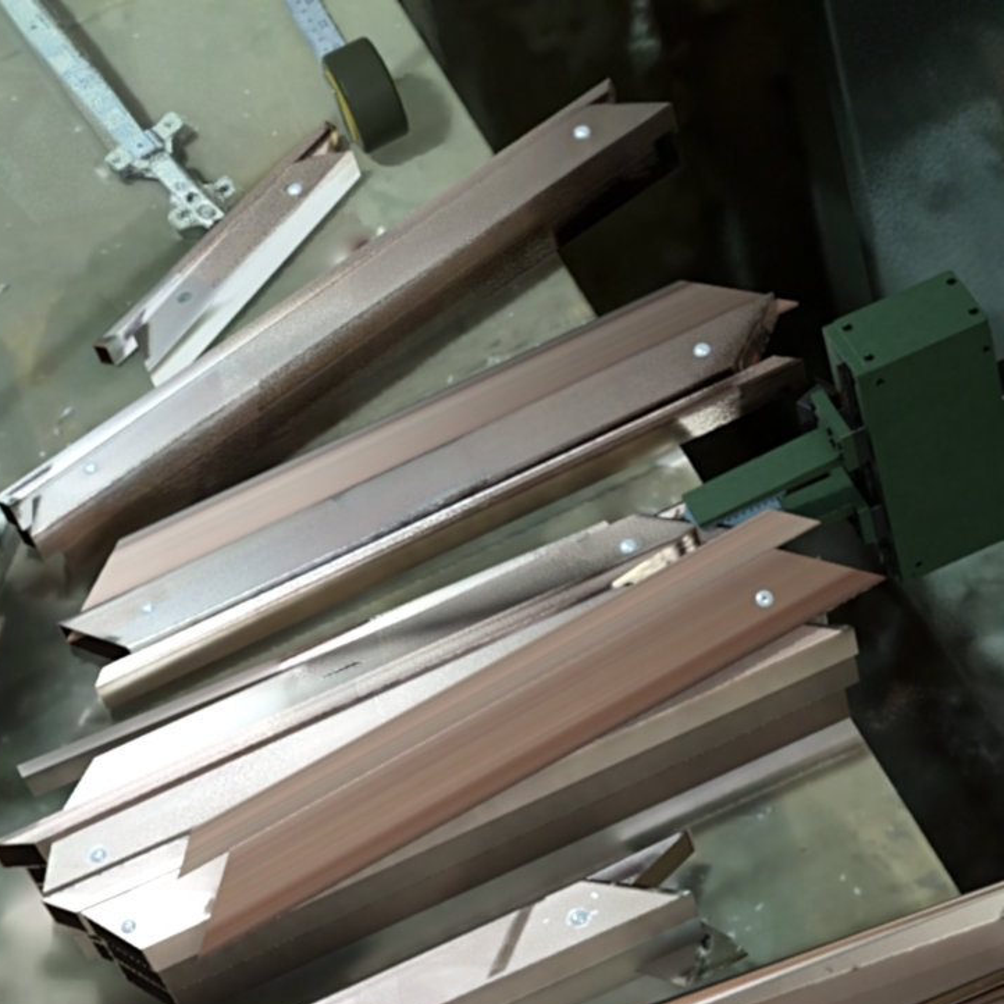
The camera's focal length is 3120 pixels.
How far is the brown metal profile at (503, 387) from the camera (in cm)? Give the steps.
True span ≈ 37.3 cm
Edges: (100, 575), (722, 287)
Span in the image = √((722 - 100)² + (575 - 287)²) = 685 px
Distance from the camera = focal length × true span / span in the image = 3120 × 37.3 / 685 = 169.9 cm
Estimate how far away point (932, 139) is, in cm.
215.3
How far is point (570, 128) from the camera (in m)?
1.75
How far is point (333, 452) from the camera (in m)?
1.71
